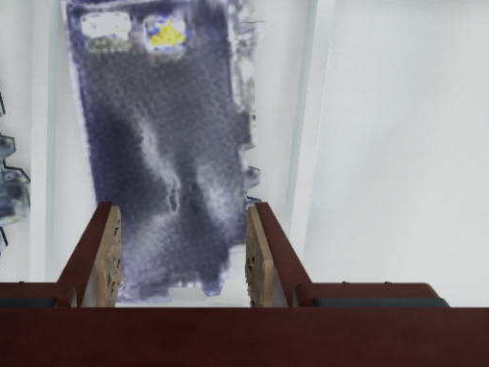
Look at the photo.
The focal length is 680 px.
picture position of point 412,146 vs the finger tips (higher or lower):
higher
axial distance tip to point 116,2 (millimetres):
15
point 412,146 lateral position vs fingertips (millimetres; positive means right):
69
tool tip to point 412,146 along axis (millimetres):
19
